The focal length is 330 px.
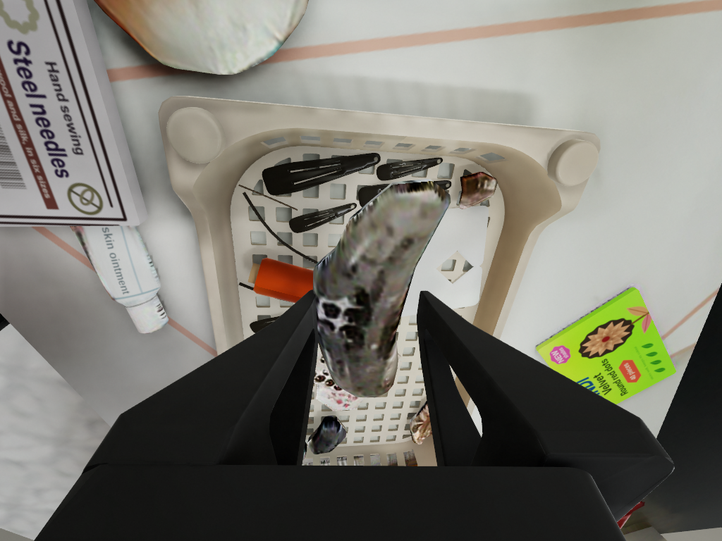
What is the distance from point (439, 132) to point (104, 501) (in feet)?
0.452

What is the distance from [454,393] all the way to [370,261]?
49mm

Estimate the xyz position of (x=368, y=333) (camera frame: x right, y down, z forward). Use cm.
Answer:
(0.3, 2.2, 11.6)

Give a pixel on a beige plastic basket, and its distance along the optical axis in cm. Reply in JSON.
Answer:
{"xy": [558, 161], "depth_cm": 13.5}

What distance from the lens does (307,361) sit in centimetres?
10.8

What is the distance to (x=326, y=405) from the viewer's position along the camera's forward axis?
249 mm

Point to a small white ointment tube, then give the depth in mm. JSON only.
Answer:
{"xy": [125, 272], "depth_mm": 172}

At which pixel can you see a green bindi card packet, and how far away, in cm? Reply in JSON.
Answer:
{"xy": [620, 351], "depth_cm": 25.8}

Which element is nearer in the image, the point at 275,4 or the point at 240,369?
the point at 240,369

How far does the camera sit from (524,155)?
0.140m

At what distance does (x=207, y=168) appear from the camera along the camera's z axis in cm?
12.8

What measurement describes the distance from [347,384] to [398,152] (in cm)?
11.4

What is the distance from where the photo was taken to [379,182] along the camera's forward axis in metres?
0.172

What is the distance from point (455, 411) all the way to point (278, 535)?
0.237 ft

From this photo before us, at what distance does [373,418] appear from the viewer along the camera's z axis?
10.44 inches

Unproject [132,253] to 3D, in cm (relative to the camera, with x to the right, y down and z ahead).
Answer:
(-12.0, -0.9, 17.1)

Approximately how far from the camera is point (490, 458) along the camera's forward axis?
0.203 ft

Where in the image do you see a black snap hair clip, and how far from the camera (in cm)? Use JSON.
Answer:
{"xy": [383, 172], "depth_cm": 16.8}

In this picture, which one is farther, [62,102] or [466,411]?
[62,102]

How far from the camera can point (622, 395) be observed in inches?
11.29

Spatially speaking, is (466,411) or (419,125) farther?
(419,125)
